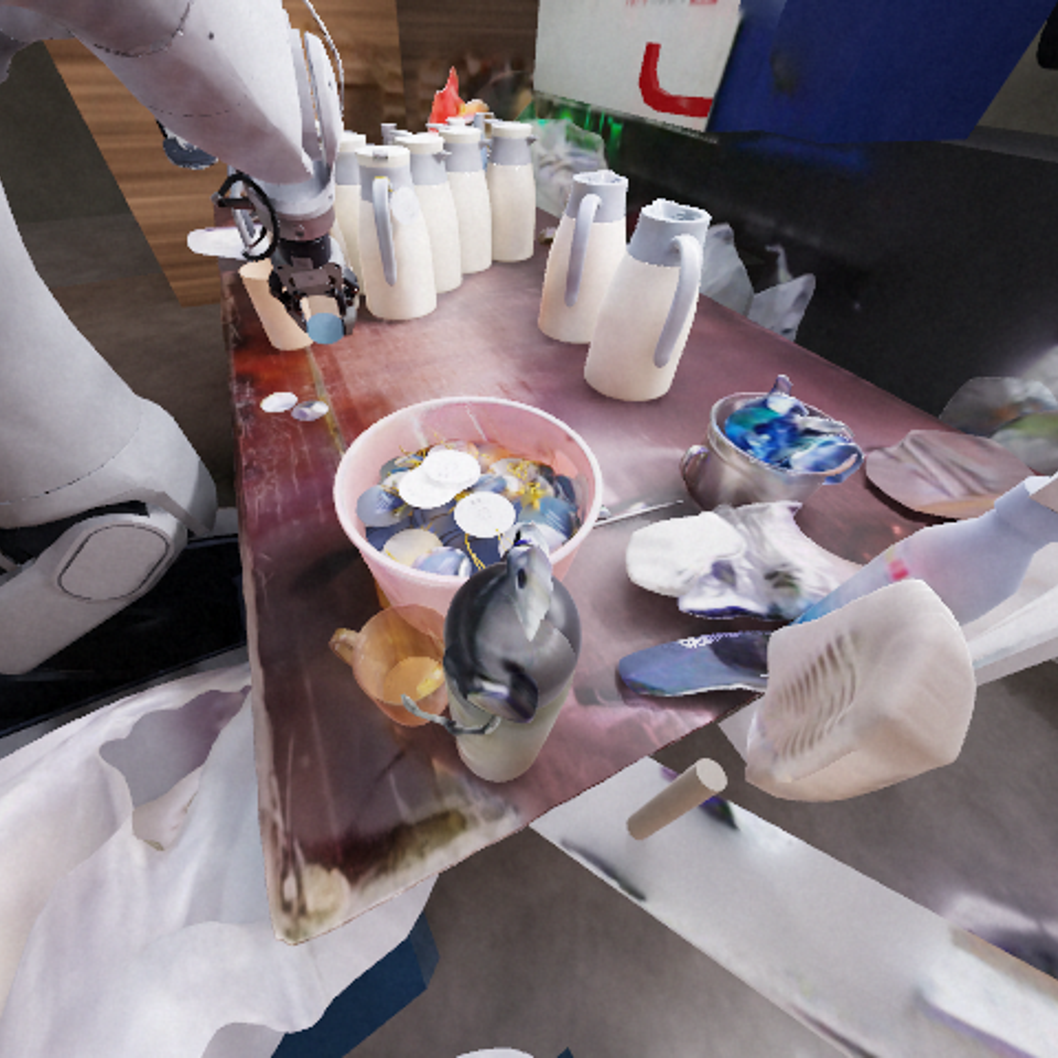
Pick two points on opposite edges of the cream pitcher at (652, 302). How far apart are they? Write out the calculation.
Actual span ~ 12.7 cm
Opposite edges: (608, 287), (694, 316)
Span in pixels = sqrt((694 - 608)**2 + (316 - 287)**2) = 91 px
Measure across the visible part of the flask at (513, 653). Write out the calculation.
Actual span ~ 6.2 cm
Opposite edges: (445, 617), (570, 683)
Span in pixels = sqrt((570 - 445)**2 + (683 - 617)**2) = 141 px
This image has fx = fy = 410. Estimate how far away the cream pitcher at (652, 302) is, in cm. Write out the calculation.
Distance from the camera = focal length * actual span / span in pixels = 410 * 12.7 / 91 = 57.2 cm
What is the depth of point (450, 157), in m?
0.854
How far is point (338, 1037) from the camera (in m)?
0.519
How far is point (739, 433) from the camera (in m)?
0.458
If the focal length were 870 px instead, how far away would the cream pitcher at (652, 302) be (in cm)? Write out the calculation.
Distance from the camera = focal length * actual span / span in pixels = 870 * 12.7 / 91 = 121.4 cm
